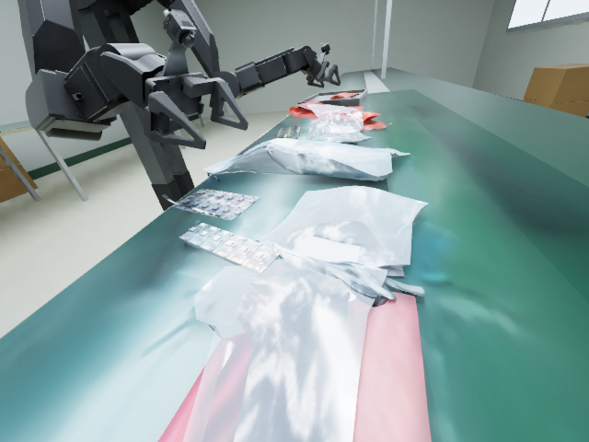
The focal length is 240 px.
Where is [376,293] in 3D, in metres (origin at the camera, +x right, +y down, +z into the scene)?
(0.065, 0.057, 0.188)

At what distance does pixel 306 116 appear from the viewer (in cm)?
97.9

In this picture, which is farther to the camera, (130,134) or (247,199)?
(130,134)

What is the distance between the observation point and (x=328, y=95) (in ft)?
4.633

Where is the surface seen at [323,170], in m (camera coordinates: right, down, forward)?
(0.048, -0.082, 0.390)

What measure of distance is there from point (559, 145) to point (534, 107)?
396 mm

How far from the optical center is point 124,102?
1.287 feet

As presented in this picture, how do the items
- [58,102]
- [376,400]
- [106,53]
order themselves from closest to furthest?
[376,400]
[106,53]
[58,102]

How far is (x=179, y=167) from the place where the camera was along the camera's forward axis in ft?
3.304

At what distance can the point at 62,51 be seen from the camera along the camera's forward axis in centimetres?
50.8

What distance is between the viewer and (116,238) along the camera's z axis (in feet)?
5.895

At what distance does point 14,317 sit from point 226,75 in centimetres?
163.5

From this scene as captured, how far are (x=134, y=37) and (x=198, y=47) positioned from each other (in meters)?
0.196

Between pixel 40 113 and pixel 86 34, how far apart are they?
447 mm

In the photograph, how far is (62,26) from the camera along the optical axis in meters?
0.490

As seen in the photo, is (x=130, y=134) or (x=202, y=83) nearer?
(x=202, y=83)

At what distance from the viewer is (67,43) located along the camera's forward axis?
20.02 inches
